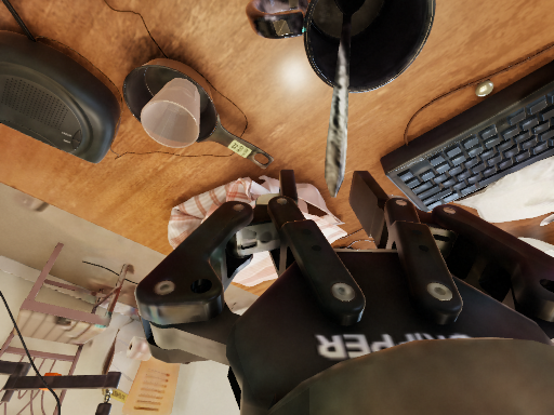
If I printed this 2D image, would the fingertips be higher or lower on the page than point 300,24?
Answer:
Lower
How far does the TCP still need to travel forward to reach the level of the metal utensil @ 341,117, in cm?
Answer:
6.2 cm
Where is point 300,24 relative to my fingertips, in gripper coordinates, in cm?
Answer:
Left 0.8 cm / up 8.3 cm / forward 7.8 cm
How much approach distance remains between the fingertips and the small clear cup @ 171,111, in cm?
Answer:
17.0 cm
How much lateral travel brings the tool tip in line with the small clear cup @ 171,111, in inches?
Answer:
Left 5.3 in
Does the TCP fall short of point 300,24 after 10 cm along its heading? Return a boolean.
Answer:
False
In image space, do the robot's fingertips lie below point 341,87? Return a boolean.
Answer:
True
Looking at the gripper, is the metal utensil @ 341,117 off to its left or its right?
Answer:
Right
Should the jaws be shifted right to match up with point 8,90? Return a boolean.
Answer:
False
